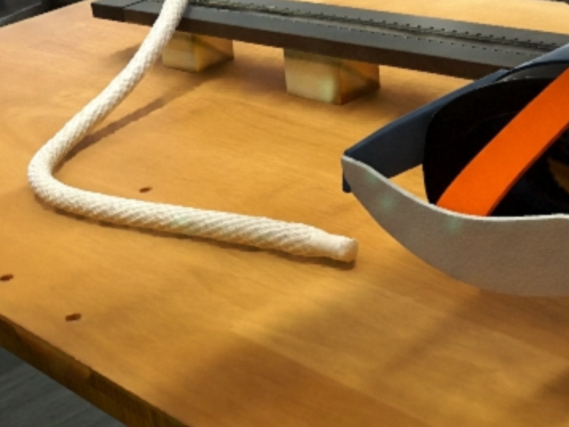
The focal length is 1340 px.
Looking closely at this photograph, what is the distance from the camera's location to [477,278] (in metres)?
0.537

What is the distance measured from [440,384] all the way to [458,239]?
0.333 ft

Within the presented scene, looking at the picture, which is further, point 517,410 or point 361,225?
point 361,225

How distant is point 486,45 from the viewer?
0.883m

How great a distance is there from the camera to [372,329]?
0.663m

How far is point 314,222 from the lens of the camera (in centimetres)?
79.3

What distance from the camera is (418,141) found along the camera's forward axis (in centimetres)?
61.4

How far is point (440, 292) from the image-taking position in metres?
0.687

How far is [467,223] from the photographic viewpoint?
51.8 cm

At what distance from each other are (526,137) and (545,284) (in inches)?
2.52

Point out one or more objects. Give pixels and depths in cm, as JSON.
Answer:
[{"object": "white rope", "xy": [193, 222], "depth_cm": 78.9}, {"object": "long black rail", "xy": [346, 61], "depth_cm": 96.8}]

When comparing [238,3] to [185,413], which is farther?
[238,3]

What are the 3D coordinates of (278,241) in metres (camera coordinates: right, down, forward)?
(-0.004, 0.016, 0.753)

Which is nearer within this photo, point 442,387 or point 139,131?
point 442,387

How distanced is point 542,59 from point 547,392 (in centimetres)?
15.3

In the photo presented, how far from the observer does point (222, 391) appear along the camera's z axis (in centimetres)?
62.9

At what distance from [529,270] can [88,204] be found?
15.43 inches

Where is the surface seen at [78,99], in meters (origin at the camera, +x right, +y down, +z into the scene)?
(-0.168, -0.093, 1.091)
